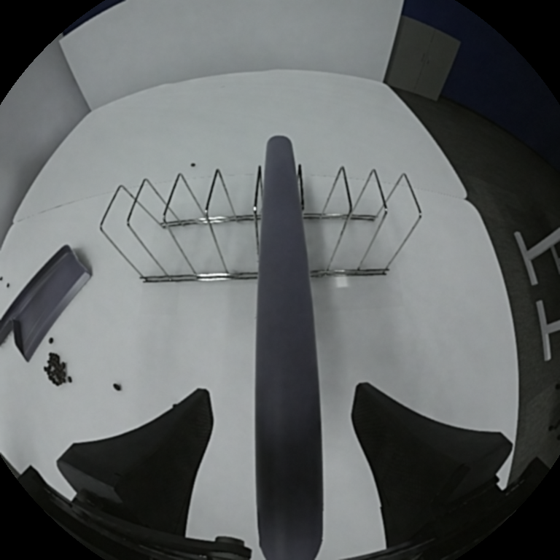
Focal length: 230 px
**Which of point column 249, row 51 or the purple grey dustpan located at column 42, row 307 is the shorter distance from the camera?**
The purple grey dustpan located at column 42, row 307.

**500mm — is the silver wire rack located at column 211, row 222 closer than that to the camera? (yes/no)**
Yes.

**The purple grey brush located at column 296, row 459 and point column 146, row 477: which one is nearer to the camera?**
Point column 146, row 477.

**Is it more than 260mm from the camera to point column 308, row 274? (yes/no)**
No.

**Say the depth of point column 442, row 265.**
About 267mm.

